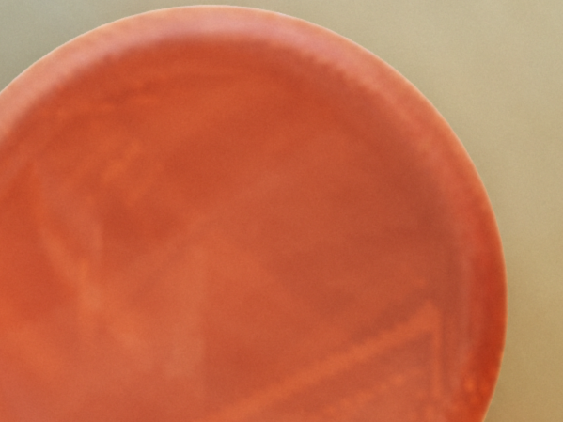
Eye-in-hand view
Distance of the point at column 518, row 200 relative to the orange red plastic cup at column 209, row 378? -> Approximately 0.096 m.
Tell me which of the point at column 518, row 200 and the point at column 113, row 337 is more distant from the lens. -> The point at column 518, row 200.
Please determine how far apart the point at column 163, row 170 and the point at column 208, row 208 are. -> Approximately 0.005 m.
